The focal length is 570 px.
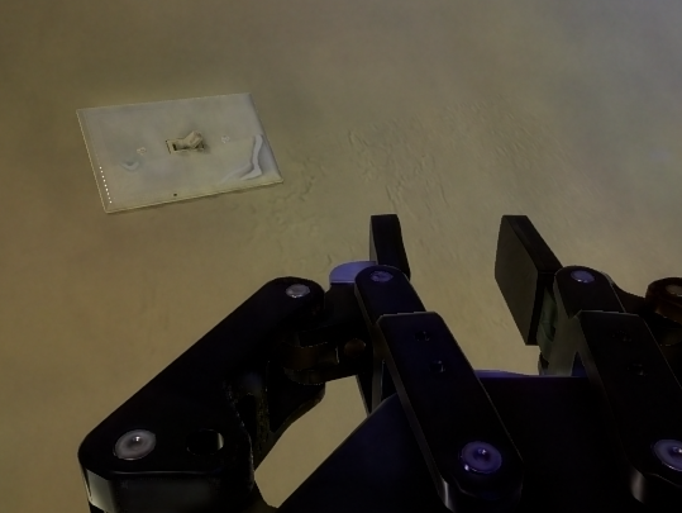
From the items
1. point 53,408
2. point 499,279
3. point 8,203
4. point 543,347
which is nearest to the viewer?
point 543,347

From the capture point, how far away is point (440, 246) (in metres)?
0.469

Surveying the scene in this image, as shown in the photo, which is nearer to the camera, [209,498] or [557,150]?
[209,498]

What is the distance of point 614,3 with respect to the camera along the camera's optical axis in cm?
69.4

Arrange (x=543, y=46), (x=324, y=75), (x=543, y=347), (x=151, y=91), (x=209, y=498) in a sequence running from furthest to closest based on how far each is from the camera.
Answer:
(x=543, y=46) → (x=324, y=75) → (x=151, y=91) → (x=543, y=347) → (x=209, y=498)

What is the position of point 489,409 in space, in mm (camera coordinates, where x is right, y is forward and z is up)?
(21, 80, -22)

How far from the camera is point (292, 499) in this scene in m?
0.078

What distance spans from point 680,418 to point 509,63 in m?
0.565

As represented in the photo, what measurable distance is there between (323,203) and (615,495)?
0.380 m

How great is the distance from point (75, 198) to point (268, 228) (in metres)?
0.129

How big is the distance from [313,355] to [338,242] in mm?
316

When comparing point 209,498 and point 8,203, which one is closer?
point 209,498

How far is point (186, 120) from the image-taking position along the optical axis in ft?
1.382

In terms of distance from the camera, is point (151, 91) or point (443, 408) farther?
point (151, 91)

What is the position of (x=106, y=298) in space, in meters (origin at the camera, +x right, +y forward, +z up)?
(-0.147, 0.365, -0.026)

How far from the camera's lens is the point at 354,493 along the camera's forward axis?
0.076 m

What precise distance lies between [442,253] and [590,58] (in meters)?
0.343

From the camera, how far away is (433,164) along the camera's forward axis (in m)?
0.498

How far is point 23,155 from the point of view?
0.379 meters

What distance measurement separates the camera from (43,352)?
1.121 ft

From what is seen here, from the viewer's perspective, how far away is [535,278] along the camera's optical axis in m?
0.135

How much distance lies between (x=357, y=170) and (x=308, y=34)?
0.136 m

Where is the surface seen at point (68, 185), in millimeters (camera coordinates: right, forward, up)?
(-179, 382, 47)
